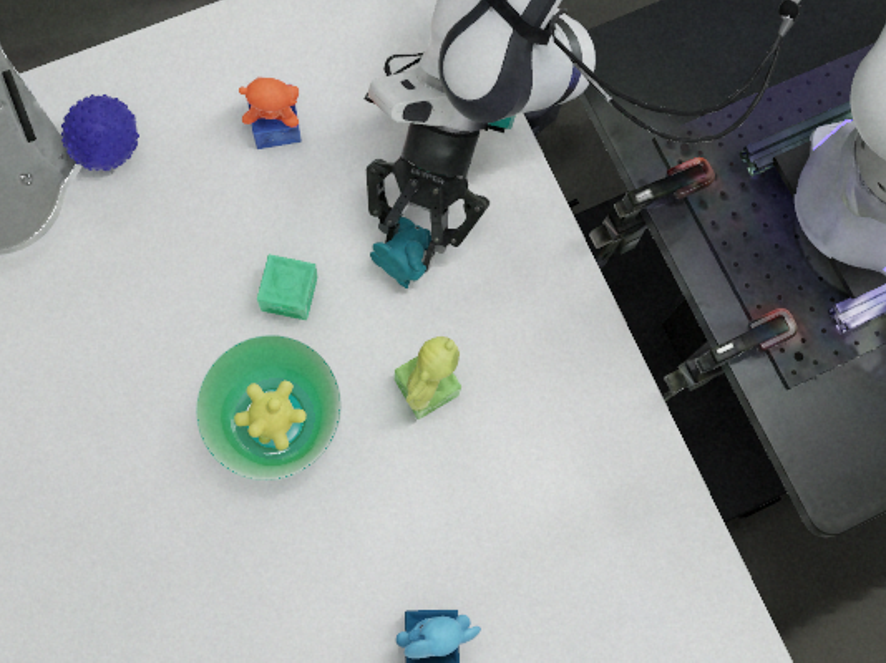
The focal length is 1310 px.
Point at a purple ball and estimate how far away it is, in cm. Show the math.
Location: (115, 141)
Edge pixels: (61, 132), (137, 132)
Span in the image = 137 - 61 = 76 px
Real span ≈ 8.3 cm
Depth = focal length · real span / span in the image = 1310 · 8.3 / 76 = 143.1 cm
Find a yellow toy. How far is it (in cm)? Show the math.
Location: (422, 387)
Edge pixels: (406, 399), (452, 339)
Span in the image = √((452 - 406)² + (399 - 339)²) = 76 px
Real span ≈ 8.2 cm
Depth = focal length · real span / span in the image = 1310 · 8.2 / 76 = 141.3 cm
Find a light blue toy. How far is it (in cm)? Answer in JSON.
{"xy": [440, 629], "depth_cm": 123.7}
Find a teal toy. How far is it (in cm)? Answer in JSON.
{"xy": [407, 251], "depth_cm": 142.1}
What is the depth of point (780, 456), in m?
1.340
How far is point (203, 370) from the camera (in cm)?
144.8
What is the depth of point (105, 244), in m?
1.490
